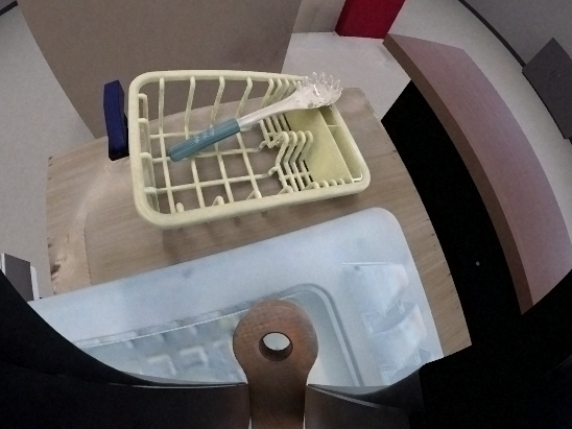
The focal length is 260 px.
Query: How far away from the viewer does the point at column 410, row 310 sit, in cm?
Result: 11.8
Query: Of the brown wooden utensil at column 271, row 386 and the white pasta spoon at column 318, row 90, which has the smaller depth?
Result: brown wooden utensil
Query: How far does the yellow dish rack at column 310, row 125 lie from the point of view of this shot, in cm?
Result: 23.5
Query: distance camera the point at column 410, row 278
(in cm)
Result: 14.3
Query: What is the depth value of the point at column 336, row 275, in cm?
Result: 13.6
